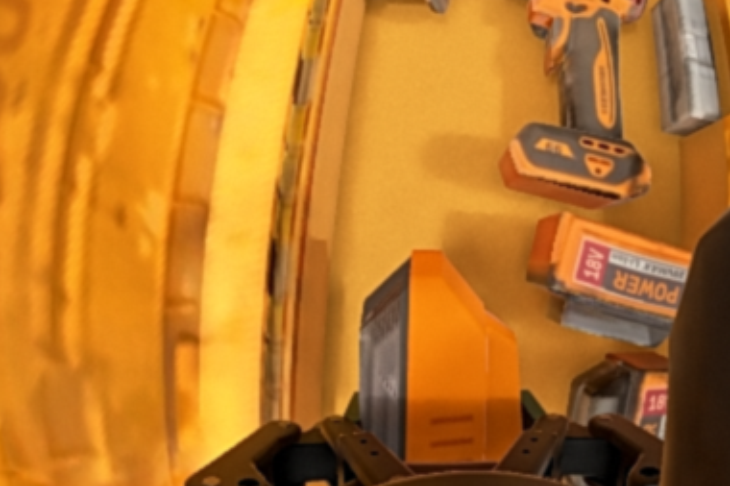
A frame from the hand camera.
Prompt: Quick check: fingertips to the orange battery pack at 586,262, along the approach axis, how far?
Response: ~5.3 cm.

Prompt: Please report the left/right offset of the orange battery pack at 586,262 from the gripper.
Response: Right: 9.0 cm.

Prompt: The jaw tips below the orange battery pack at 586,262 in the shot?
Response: Yes.

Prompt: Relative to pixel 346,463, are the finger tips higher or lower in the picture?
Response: Higher.

